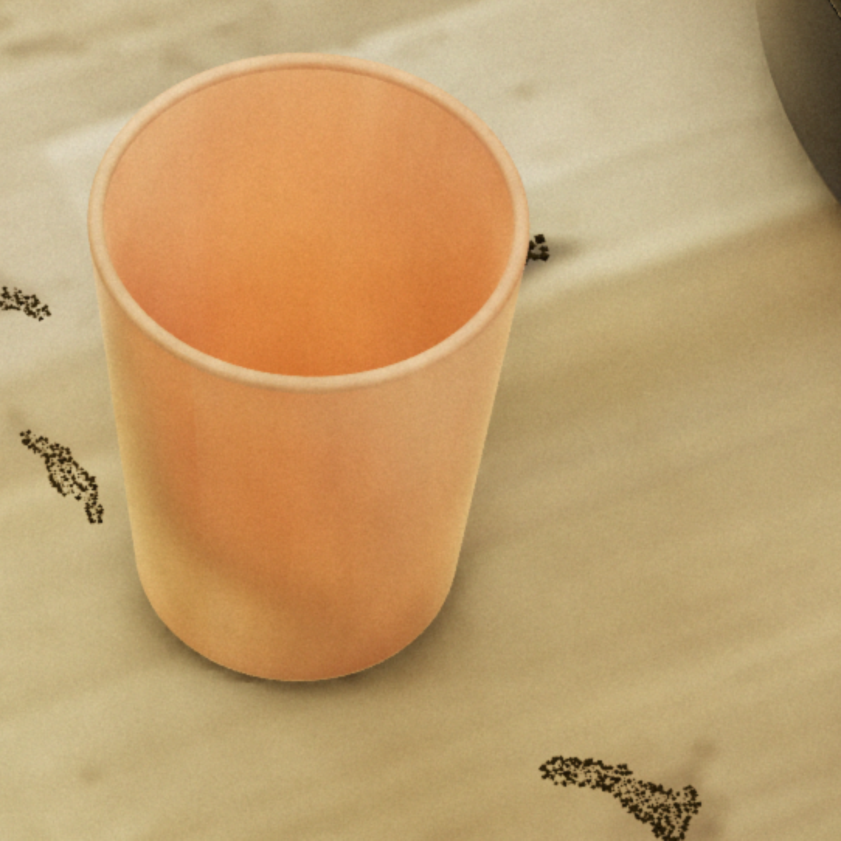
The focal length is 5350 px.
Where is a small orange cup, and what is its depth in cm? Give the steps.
Pixel: (362, 222)
Opposite edges: (283, 54), (373, 665)
Size in pixels = sqrt((373 - 283)**2 + (665 - 54)**2) = 618 px
Actual size ~ 6.2 cm
Distance from the camera = focal length * actual size / size in pixels = 5350 * 6.2 / 618 = 53.7 cm
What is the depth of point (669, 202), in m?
0.57
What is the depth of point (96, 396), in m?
0.55
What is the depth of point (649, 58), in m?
0.58
